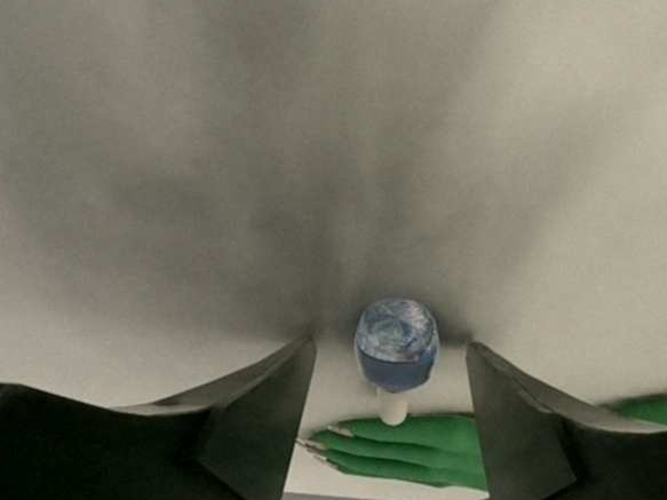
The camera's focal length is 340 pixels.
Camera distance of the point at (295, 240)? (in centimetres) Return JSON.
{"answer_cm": 11.4}

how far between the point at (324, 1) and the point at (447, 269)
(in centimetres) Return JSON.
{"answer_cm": 7.6}

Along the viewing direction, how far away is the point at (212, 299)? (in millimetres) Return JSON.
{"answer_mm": 141}

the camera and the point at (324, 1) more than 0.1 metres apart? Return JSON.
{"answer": false}

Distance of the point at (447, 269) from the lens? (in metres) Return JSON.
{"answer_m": 0.111}

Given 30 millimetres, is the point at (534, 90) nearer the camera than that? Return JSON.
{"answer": false}

